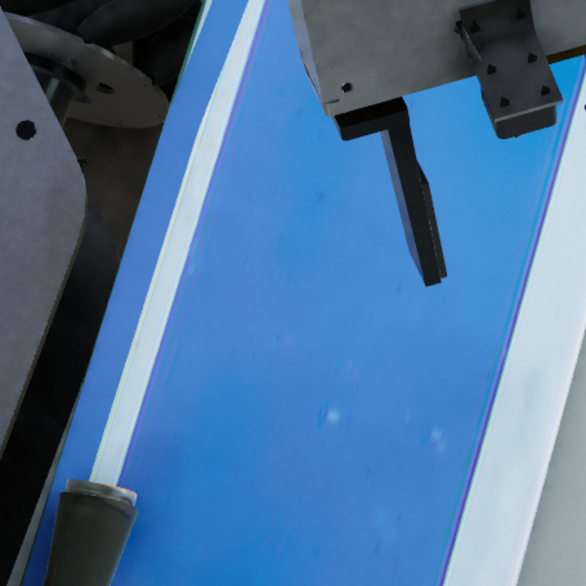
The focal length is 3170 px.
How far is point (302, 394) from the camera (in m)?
1.35
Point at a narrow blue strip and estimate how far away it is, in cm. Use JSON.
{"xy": [144, 250], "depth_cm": 137.2}
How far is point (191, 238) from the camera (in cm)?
137.3
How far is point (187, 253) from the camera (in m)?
1.37
